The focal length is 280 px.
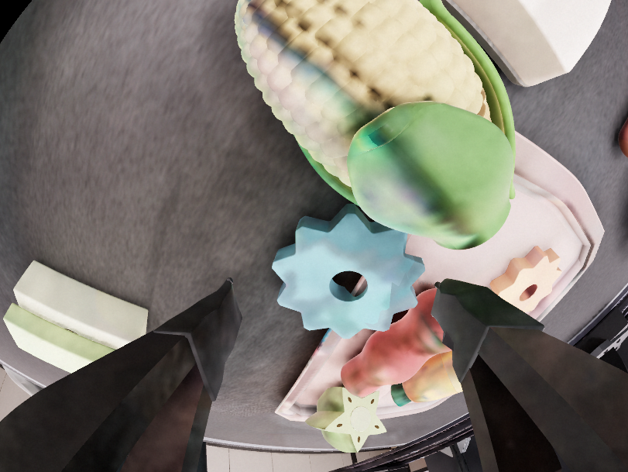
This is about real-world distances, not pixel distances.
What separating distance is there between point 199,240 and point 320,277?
0.045 m

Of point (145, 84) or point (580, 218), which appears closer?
point (145, 84)

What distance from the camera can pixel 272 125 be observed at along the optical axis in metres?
0.074

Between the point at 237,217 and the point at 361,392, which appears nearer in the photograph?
the point at 237,217

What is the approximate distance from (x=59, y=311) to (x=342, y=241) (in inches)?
4.72

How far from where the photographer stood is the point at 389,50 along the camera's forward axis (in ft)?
0.100

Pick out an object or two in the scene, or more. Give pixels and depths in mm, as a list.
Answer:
- toy screwdriver [625, 140]: 67 mm

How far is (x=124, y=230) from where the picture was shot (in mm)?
86

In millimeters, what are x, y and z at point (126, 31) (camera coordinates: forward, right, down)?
(50, -53, -58)

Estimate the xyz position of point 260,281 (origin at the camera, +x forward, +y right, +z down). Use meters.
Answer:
(0.107, -0.021, 0.018)

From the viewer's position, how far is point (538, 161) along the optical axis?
7.2cm

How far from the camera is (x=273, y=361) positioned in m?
0.142

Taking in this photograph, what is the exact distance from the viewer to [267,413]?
0.192 meters

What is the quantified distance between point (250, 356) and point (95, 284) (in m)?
0.088

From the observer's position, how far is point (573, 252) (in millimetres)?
116

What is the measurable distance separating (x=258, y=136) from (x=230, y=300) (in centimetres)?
4.6

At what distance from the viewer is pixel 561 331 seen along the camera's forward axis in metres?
0.197

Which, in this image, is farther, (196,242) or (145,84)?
(196,242)
